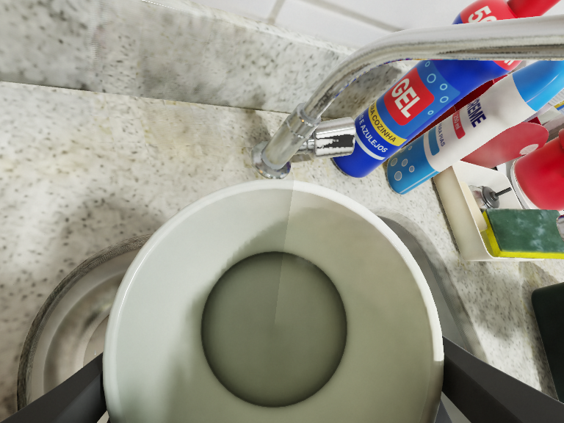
gripper-frame offset to the chrome faucet handle at (x=341, y=133)? right 2.9 in; up 0.6 in; forward 9.2 in
How far would the fingers have to move in a straight line to touch the chrome faucet at (x=278, y=153)? roughly 8.8 in
Tell me the along-axis distance from the gripper's tips to the chrome faucet spout at (x=507, y=46). roughly 2.8 in
To line the hand up with the chrome faucet spout at (x=507, y=46), how far left or right, and how far up or down? right 4.2 in; up 3.4 in
